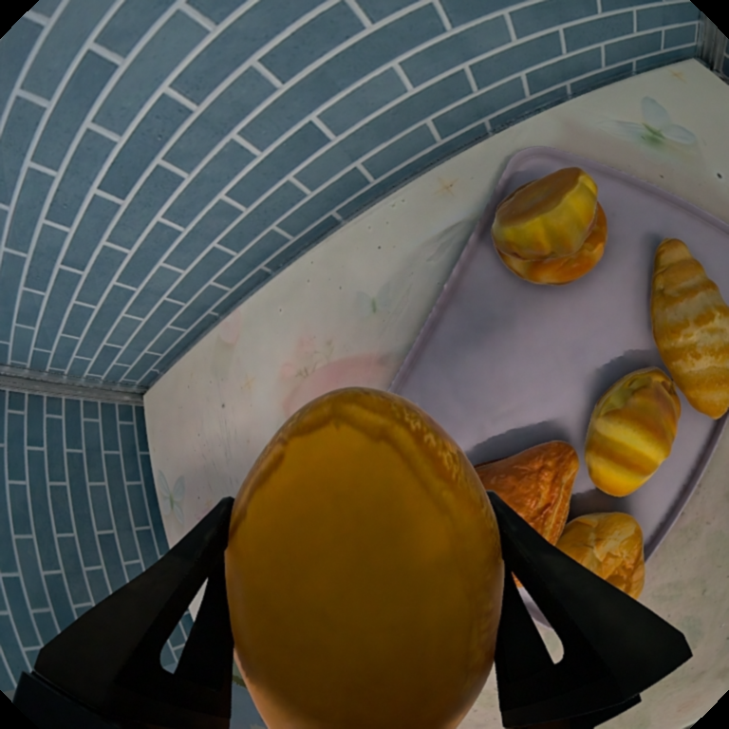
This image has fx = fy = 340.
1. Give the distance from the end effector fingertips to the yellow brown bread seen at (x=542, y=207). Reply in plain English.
The yellow brown bread seen at (x=542, y=207) is located 22.0 cm from the end effector's fingertips.
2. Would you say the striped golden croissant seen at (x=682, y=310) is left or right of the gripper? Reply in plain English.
Relative to the gripper, the striped golden croissant seen at (x=682, y=310) is on the right.
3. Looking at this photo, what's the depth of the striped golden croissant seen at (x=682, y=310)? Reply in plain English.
The striped golden croissant seen at (x=682, y=310) has a depth from the camera of 15.6 cm.
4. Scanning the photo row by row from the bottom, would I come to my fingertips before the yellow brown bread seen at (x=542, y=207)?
Yes.
